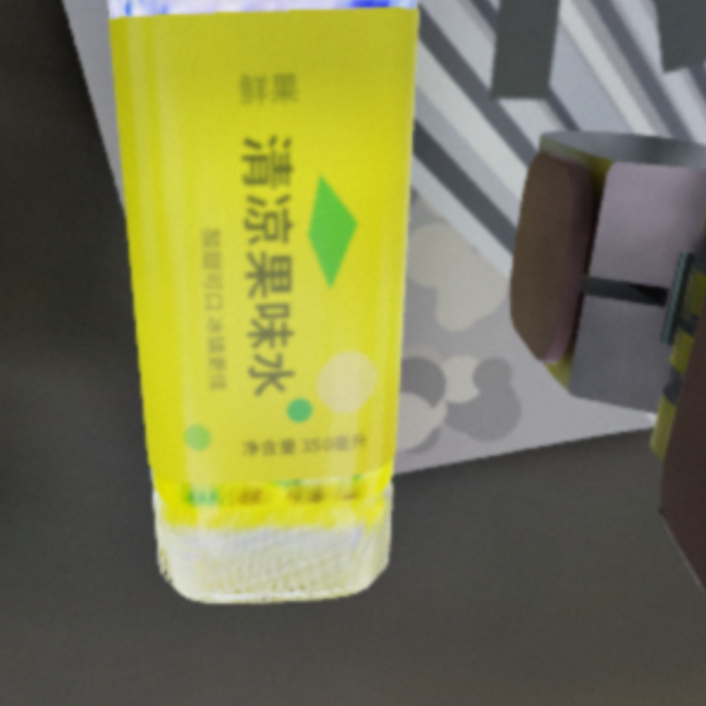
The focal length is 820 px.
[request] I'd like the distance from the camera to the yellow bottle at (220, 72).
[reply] 14.2 centimeters.
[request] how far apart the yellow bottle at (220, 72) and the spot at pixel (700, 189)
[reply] 7.8 centimeters.
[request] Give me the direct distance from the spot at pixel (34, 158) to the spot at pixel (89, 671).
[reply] 15.8 centimeters.
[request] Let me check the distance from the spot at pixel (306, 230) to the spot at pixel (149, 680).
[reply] 17.4 centimeters.
